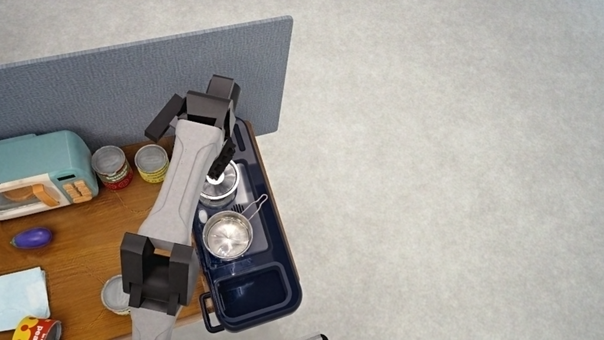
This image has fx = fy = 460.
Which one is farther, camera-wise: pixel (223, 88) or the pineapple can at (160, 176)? pineapple can at (160, 176)
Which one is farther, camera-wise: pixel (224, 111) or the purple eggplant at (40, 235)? purple eggplant at (40, 235)
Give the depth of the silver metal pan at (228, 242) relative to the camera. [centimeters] 94
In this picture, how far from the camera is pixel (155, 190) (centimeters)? 102
